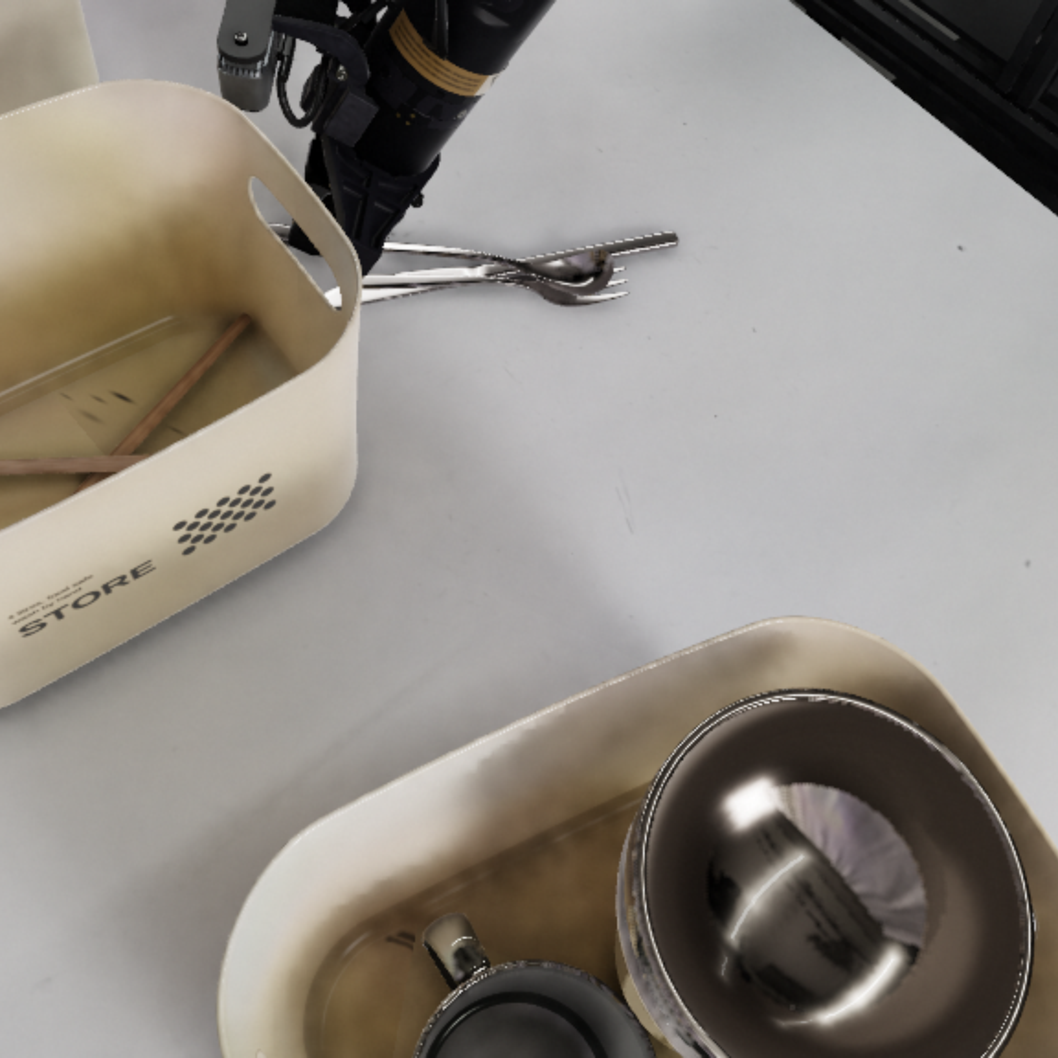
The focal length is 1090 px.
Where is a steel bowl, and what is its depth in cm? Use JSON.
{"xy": [836, 882], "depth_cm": 36.4}
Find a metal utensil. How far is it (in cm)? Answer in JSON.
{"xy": [427, 281], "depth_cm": 59.7}
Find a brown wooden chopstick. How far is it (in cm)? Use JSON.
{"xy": [50, 465], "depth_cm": 50.3}
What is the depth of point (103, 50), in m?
0.669
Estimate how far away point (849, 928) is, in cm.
35.7
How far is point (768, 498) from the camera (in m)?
0.559
